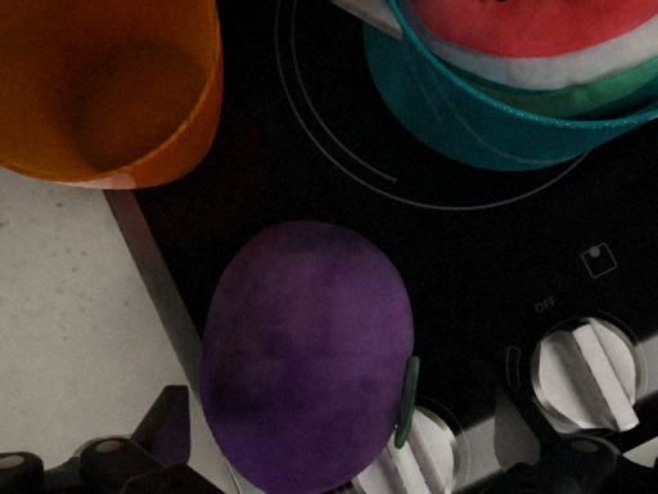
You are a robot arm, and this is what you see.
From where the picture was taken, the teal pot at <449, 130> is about 21 cm away.
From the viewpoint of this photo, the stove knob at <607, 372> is 22 cm away.
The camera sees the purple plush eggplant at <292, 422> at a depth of 18 cm.
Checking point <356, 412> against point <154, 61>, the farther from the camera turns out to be point <154, 61>.
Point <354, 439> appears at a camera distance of 18 cm.
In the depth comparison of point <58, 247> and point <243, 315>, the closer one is point <243, 315>.
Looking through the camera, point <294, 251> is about 19 cm away.
